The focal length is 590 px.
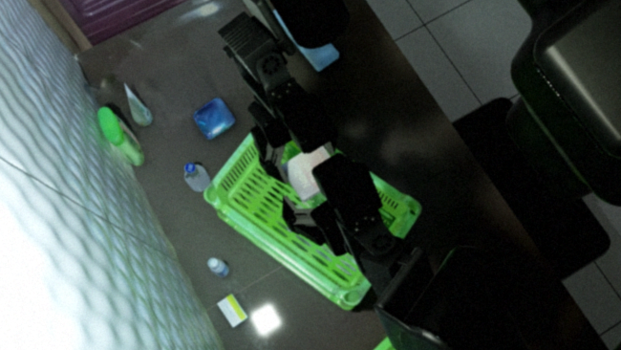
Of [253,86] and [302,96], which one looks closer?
[302,96]

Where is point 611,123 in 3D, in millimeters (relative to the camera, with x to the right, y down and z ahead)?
(275, -47, 538)

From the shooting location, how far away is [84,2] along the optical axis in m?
1.223

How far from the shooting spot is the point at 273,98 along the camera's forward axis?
2.303 feet

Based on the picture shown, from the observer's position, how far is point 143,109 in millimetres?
1158

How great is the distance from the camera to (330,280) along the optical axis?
0.926m

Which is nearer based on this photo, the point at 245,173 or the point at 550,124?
the point at 550,124

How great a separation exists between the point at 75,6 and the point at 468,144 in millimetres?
1177

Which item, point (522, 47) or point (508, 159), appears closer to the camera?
point (522, 47)

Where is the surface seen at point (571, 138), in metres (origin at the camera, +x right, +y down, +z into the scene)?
(0.333, -0.047, 0.753)

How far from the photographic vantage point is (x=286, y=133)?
0.778 m

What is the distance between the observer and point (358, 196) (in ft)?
2.204

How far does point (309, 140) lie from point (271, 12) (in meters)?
0.148

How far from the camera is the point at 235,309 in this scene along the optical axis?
108.8 cm

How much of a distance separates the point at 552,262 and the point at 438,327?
1.307 m

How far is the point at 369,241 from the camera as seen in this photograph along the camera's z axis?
0.657 m

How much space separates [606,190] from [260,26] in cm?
47.8
